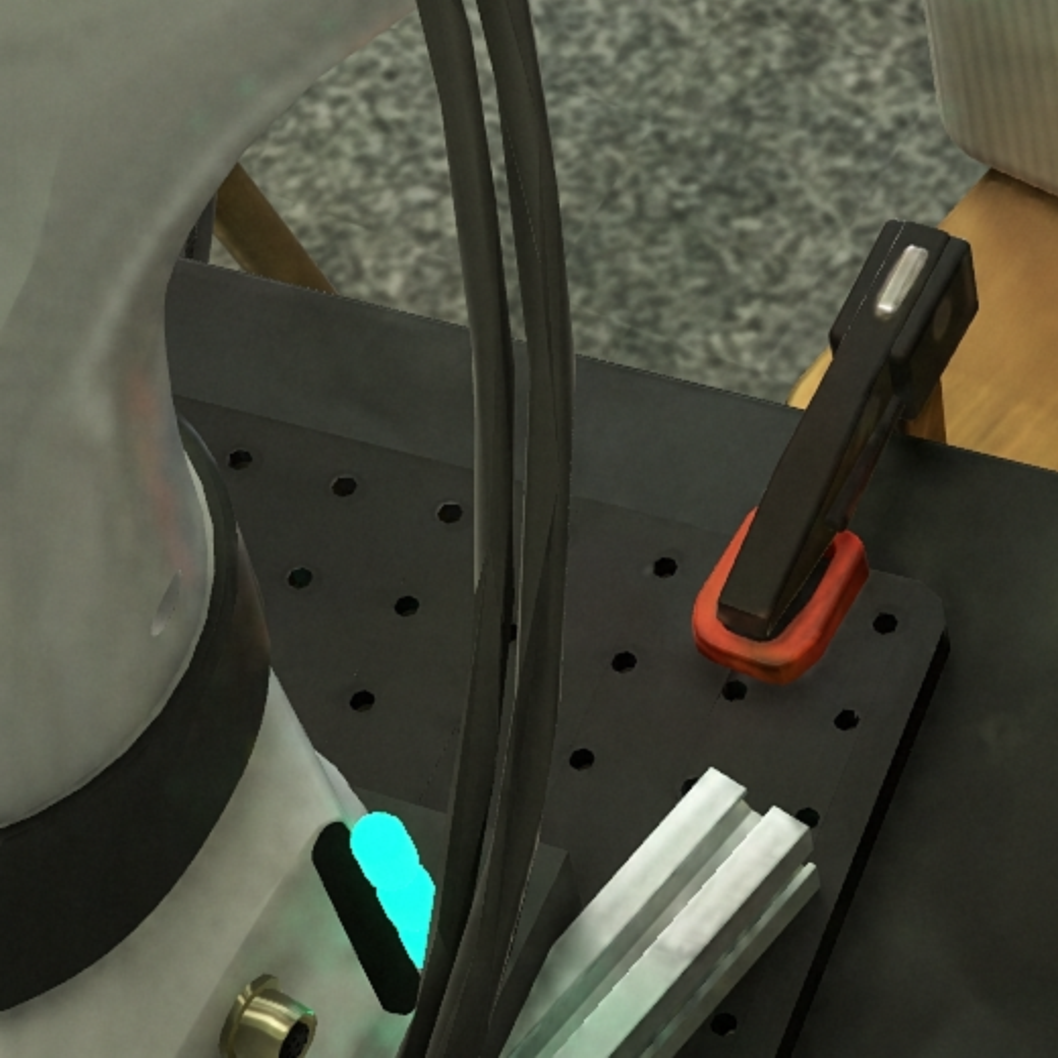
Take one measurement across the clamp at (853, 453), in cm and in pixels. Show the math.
Real size ≈ 10.8 cm
Opposite edges: (745, 673), (961, 238)
Size in pixels = √((961 − 745)² + (673 − 238)²) = 486 px
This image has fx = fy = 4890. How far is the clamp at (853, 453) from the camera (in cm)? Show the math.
Distance from the camera = focal length × real size / size in pixels = 4890 × 10.8 / 486 = 108.7 cm
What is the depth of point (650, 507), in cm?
108.4
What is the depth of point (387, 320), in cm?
111.9
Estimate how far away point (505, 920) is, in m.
0.686
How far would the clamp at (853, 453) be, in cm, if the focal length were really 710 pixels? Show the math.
Distance from the camera = focal length × real size / size in pixels = 710 × 10.8 / 486 = 15.8 cm
